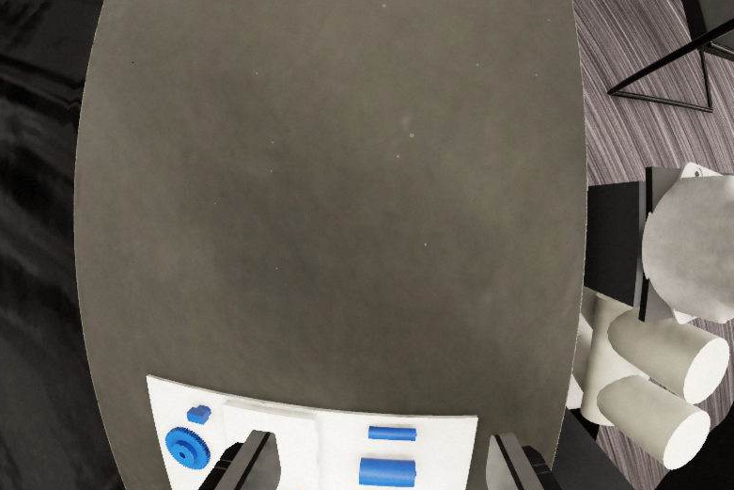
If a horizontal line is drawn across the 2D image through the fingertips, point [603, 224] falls above it.
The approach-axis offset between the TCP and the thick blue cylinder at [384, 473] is 21.2 cm.
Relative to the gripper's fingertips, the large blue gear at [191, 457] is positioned 23.5 cm left, 21.2 cm down and 22.3 cm forward.
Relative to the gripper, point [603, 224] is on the right.
